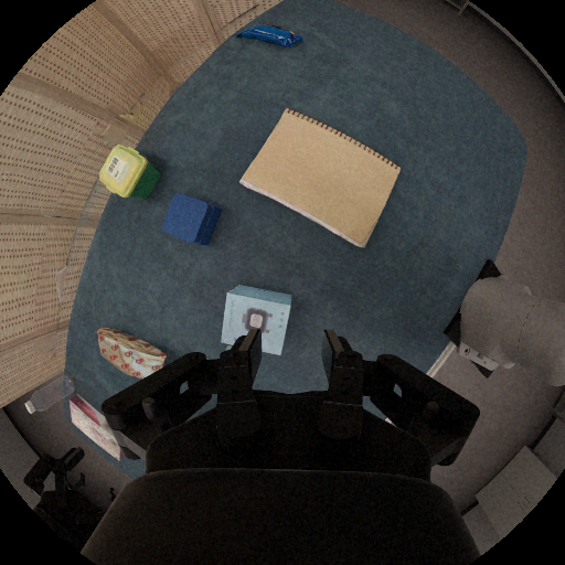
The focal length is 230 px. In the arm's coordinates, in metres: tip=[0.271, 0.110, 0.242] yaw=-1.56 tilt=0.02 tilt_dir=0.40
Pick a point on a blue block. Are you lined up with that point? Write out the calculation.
Blue block: at (195, 225)
Where the gripper would land: (293, 291)
Offset right in the picture ≈ -0.130 m
Offset up in the picture ≈ 0.098 m
Picture right, in the arm's axes = (cos(yaw), sin(yaw)) = (cos(-1.56), sin(-1.56)) = (0.011, -1.000)
Picture up, in the arm's axes = (-sin(yaw), cos(yaw)) = (1.000, 0.011)
Move = offset right × picture right + offset up × picture up = -0.130 × (0.011, -1.000) + 0.098 × (1.000, 0.011) = (0.097, 0.131) m
New position = tip + move = (0.271, 0.110) + (0.097, 0.131) = (0.368, 0.241) m
Length of the move = √(0.097² + 0.131²) = 0.163 m
Lined up (within 0.02 m)? 0.163 ≥ 0.02, so no
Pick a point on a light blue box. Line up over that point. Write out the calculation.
Light blue box: at (248, 316)
Where the gripper would land: (293, 291)
Offset right in the picture ≈ -0.056 m
Offset up in the picture ≈ -0.019 m
Picture right, in the arm's axes = (cos(yaw), sin(yaw)) = (cos(-1.56), sin(-1.56)) = (0.011, -1.000)
Picture up, in the arm's axes = (-sin(yaw), cos(yaw)) = (1.000, 0.011)
Move = offset right × picture right + offset up × picture up = -0.056 × (0.011, -1.000) + (-0.019) × (1.000, 0.011) = (-0.020, 0.056) m
New position = tip + move = (0.271, 0.110) + (-0.020, 0.056) = (0.251, 0.166) m
Length of the move = √((-0.020)² + 0.056²) = 0.059 m
Lined up before the move (within 0.02 m)? 0.059 ≥ 0.02, so no
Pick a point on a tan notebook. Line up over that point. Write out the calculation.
Tan notebook: at (327, 174)
Where the gripper would land: (293, 291)
Offset right in the picture ≈ 0.051 m
Offset up in the picture ≈ 0.177 m
Picture right, in the arm's axes = (cos(yaw), sin(yaw)) = (cos(-1.56), sin(-1.56)) = (0.011, -1.000)
Picture up, in the arm's axes = (-sin(yaw), cos(yaw)) = (1.000, 0.011)
Move = offset right × picture right + offset up × picture up = 0.051 × (0.011, -1.000) + 0.177 × (1.000, 0.011) = (0.178, -0.049) m
New position = tip + move = (0.271, 0.110) + (0.178, -0.049) = (0.449, 0.061) m
Length of the move = √(0.178² + (-0.049)²) = 0.185 m
Lined up before the move (within 0.02 m)? 0.185 ≥ 0.02, so no
